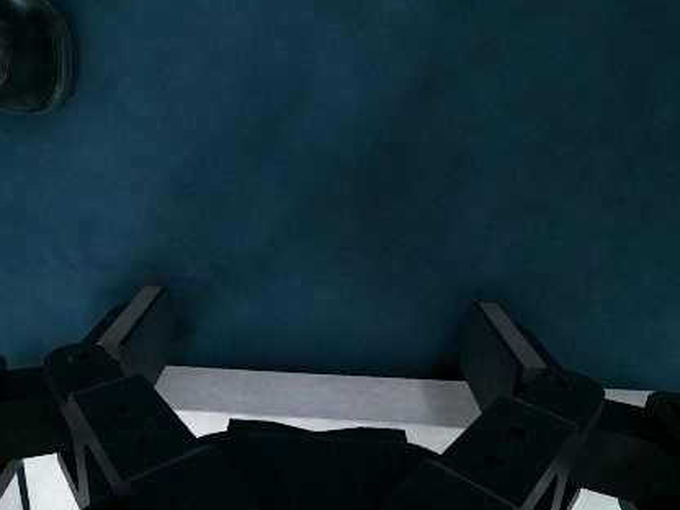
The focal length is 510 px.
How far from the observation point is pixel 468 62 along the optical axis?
5.17 inches

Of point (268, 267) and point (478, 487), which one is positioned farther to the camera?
point (268, 267)

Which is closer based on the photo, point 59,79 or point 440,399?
point 59,79

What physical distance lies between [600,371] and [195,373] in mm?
121

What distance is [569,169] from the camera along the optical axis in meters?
0.141

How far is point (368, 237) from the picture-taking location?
0.475ft

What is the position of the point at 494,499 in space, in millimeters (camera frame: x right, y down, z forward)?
(19, 30, 65)

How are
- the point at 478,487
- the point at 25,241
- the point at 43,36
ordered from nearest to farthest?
the point at 478,487 → the point at 43,36 → the point at 25,241

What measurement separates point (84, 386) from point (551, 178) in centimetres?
12.3

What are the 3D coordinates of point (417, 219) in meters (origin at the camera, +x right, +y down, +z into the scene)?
(0.021, -0.010, 0.144)

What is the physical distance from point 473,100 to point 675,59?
0.048 m

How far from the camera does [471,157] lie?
13.9 cm

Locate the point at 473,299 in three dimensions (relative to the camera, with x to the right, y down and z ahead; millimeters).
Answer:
(38, 13, 152)

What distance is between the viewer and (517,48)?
0.131m

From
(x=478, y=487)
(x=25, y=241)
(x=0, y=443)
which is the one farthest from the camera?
(x=25, y=241)

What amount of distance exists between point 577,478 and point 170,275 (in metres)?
0.111

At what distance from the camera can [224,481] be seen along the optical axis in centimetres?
6.3

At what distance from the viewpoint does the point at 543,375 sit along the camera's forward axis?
0.359 ft

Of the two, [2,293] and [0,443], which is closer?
[0,443]

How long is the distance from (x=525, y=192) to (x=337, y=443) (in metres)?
0.090

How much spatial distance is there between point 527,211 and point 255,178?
0.074 metres

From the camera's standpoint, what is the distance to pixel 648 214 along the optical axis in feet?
0.478

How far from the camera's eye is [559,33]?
13.0 cm
